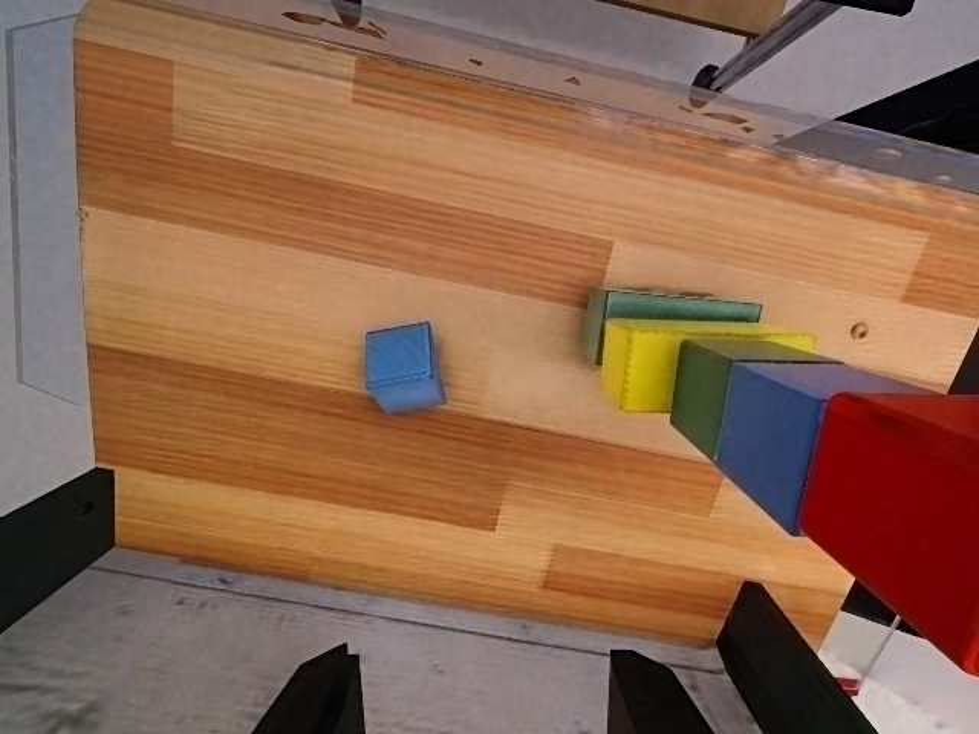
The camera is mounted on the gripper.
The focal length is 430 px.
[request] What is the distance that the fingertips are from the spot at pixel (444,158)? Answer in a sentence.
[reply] Right now, the spot at pixel (444,158) is 17.7 cm from the gripper tips.
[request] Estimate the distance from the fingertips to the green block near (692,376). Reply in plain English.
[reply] Straight-line range from the fingertips to the green block near (692,376): 9.7 cm.
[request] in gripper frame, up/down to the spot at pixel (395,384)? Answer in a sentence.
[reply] In the end effector frame, the vertical misalignment between the approach axis and the spot at pixel (395,384) is 4.1 cm up.
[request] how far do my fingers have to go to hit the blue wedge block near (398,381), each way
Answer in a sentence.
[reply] In the tool frame, the blue wedge block near (398,381) is offset from the fingertips by 3.7 cm left, 4.2 cm up and 9.9 cm forward.
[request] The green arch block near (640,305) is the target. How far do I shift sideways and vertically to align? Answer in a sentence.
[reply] Getting the TCP in line with the green arch block near (640,305) takes 5.8 cm right and 7.5 cm up.
